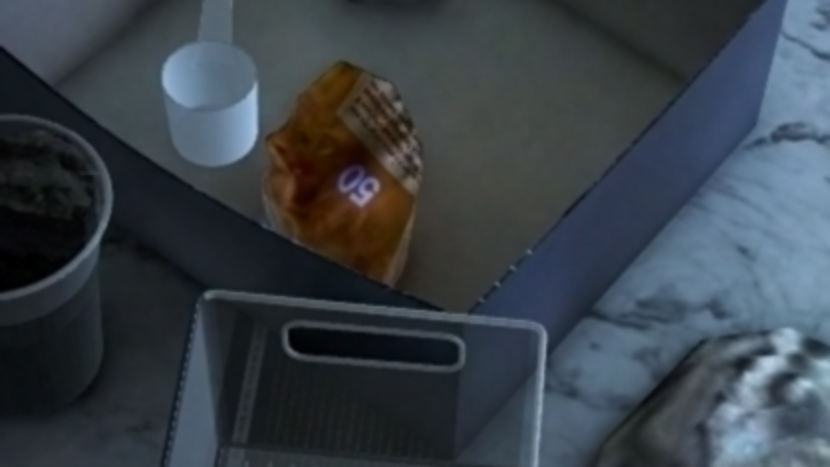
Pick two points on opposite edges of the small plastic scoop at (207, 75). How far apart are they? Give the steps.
True size ~ 4.8 cm
Edges: (161, 84), (256, 66)
Apparent size = sqrt((256 - 161)**2 + (84 - 66)**2) = 97 px
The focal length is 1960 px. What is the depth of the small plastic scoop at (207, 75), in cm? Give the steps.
Distance from the camera = focal length * true size / apparent size = 1960 * 4.8 / 97 = 97.0 cm
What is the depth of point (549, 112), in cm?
104.8
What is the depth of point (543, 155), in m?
1.03
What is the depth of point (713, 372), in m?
0.94
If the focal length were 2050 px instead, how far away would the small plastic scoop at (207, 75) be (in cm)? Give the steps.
Distance from the camera = focal length * true size / apparent size = 2050 * 4.8 / 97 = 101.4 cm
